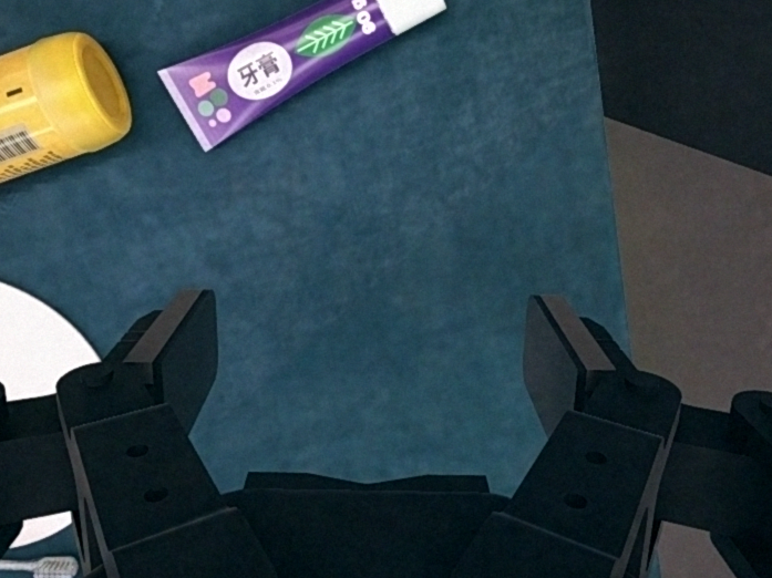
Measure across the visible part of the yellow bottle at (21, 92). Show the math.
Real span ≈ 5.9 cm
Edge pixels: (8, 53), (46, 165)
Span in the image = sqrt((46 - 8)^2 + (165 - 53)^2) = 118 px
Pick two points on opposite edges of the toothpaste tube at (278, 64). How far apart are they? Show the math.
Real span ≈ 12.9 cm
Edge pixels: (181, 111), (382, 15)
Span in the image = sqrt((382 - 181)^2 + (111 - 15)^2) = 223 px
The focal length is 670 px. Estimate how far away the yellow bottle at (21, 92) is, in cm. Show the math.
Distance = focal length * real span / span in the image = 670 * 5.9 / 118 = 33.5 cm
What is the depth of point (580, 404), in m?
0.115
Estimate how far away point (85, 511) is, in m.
0.083
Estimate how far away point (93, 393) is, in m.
0.102
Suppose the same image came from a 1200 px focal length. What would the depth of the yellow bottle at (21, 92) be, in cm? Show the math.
Distance = focal length * real span / span in the image = 1200 * 5.9 / 118 = 60.0 cm
